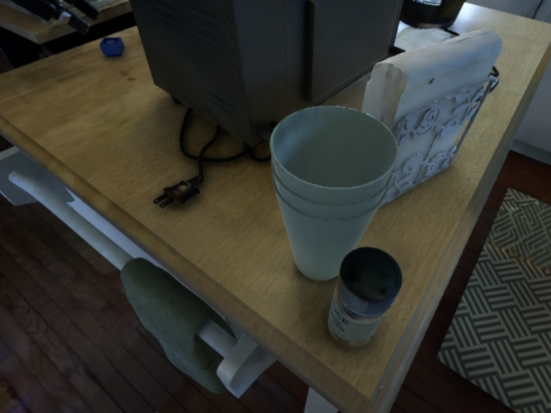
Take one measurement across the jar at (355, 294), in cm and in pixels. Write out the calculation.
Actual span: about 4.0 cm
Edges: (335, 284), (387, 310)
Span in the image = sqrt((387 - 335)^2 + (310 - 284)^2) = 58 px
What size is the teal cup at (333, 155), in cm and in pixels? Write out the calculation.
Actual span: about 8.9 cm
Edges: (271, 155), (398, 155)
Span in the image = 398 - 271 = 127 px
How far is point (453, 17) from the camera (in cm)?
73.9
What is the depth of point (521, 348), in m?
1.16
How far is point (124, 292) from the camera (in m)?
1.25
